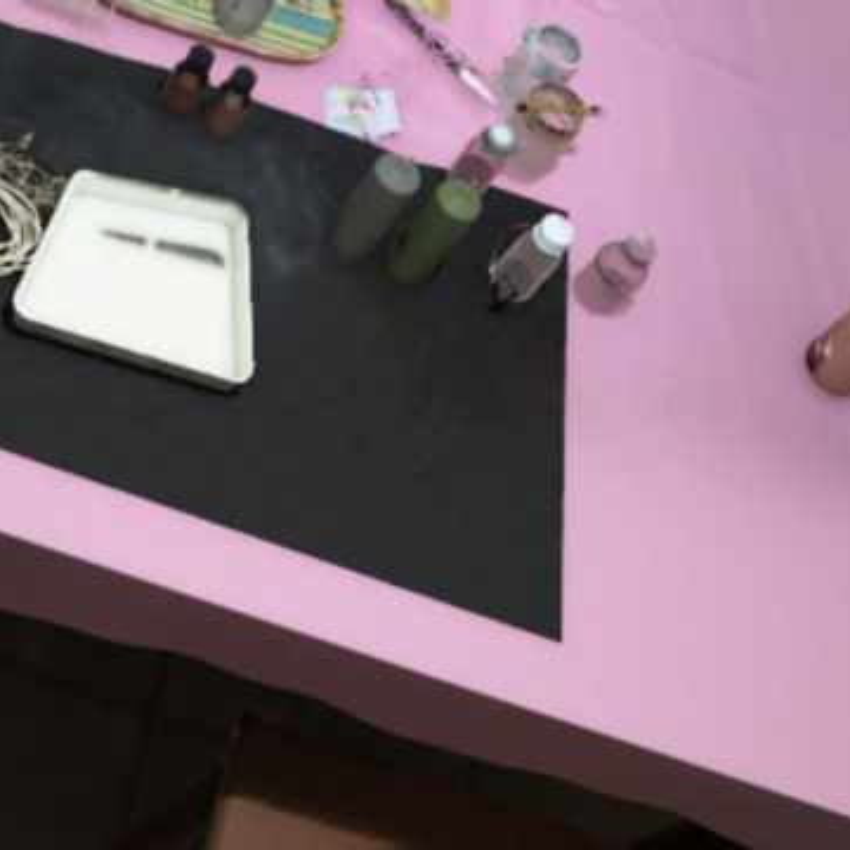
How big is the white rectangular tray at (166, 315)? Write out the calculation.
Actual span: about 16.1 cm
Edges: (42, 240), (250, 302)
Apparent span = sqrt((250 - 42)^2 + (302 - 240)^2) = 217 px
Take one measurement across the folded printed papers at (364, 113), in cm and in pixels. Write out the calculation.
Actual span: about 6.4 cm
Edges: (326, 109), (399, 117)
Apparent span = sqrt((399 - 326)^2 + (117 - 109)^2) = 73 px
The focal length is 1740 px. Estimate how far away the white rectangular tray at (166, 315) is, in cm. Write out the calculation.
Distance from the camera = focal length * actual span / apparent span = 1740 * 16.1 / 217 = 129.1 cm
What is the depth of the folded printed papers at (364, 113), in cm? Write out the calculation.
Distance from the camera = focal length * actual span / apparent span = 1740 * 6.4 / 73 = 152.5 cm
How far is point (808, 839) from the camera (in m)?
1.387
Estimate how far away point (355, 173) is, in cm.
142.8
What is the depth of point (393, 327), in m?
1.370
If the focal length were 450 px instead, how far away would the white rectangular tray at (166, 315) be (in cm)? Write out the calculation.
Distance from the camera = focal length * actual span / apparent span = 450 * 16.1 / 217 = 33.4 cm
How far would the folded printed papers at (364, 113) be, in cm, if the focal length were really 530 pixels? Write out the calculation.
Distance from the camera = focal length * actual span / apparent span = 530 * 6.4 / 73 = 46.5 cm
